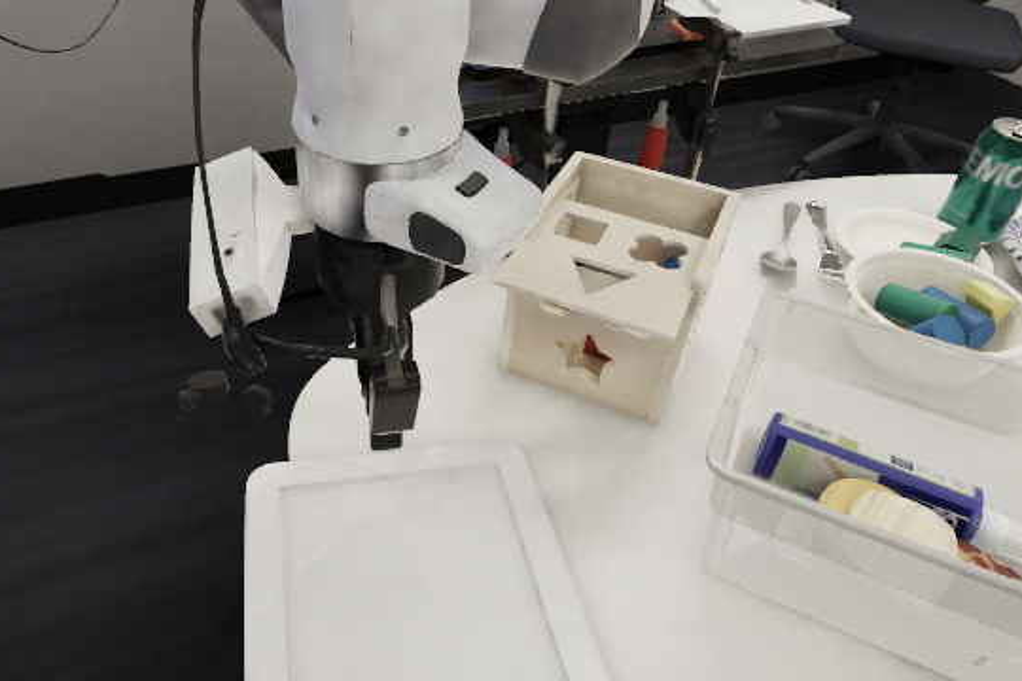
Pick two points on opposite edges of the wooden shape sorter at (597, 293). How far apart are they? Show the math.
Physical size: about 19.5 cm
Endpoints: (563, 391), (642, 168)
Size in the image = sqrt((642 - 563)^2 + (391 - 168)^2) = 237 px
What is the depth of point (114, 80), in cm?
203.2
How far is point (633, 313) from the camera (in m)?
0.538
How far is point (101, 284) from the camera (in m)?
1.973
